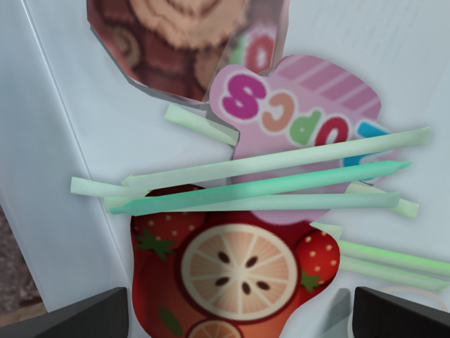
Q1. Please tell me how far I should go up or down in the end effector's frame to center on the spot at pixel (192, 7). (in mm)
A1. up 83 mm

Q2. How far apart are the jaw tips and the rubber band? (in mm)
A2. 53 mm

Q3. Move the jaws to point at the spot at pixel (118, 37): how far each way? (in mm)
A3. left 32 mm, up 75 mm

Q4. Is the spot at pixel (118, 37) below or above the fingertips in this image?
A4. above

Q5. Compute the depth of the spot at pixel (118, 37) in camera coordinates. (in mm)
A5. 95 mm

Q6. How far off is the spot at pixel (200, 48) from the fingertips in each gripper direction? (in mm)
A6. left 11 mm, up 73 mm, forward 7 mm

